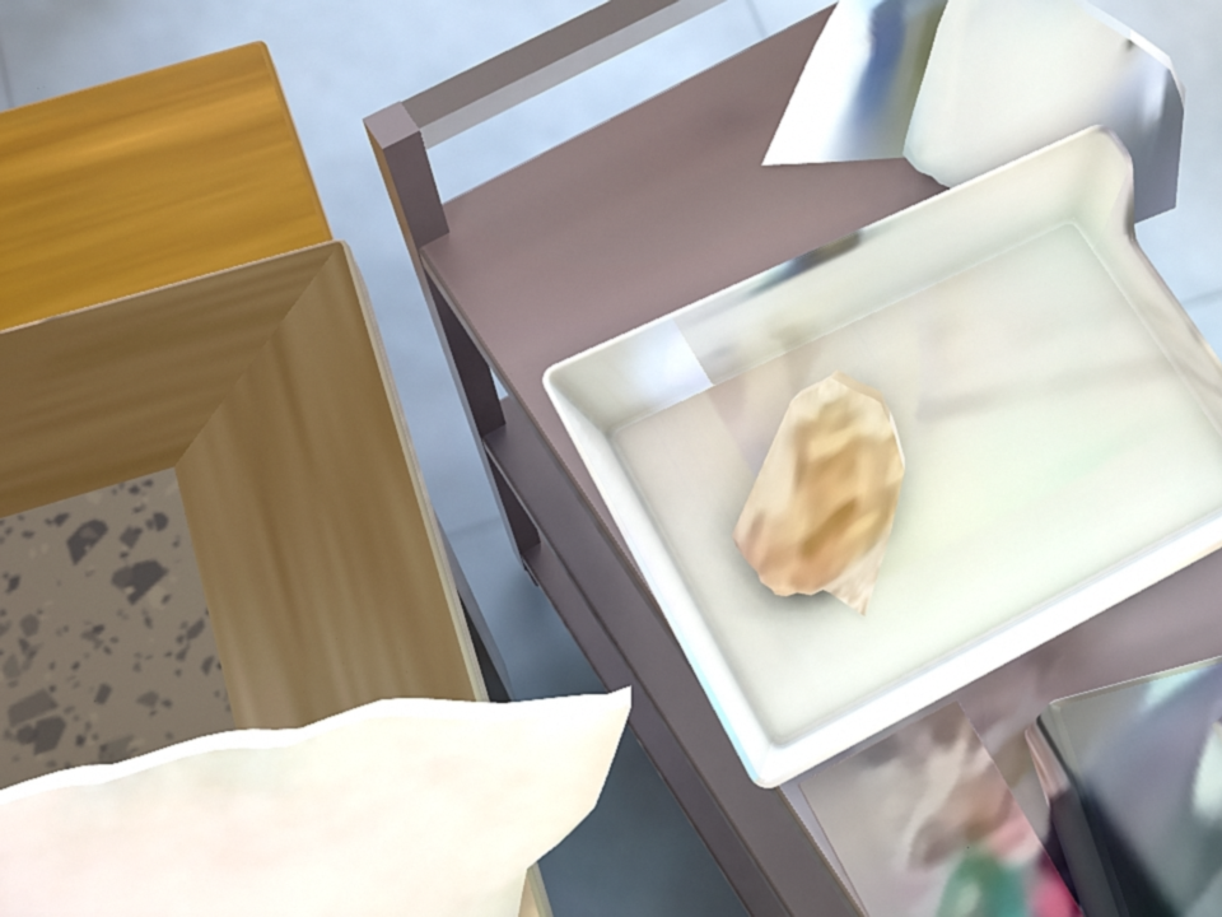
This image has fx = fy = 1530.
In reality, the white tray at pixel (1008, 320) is 25.0 cm wide.
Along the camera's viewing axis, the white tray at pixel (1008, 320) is 89.4 cm out.
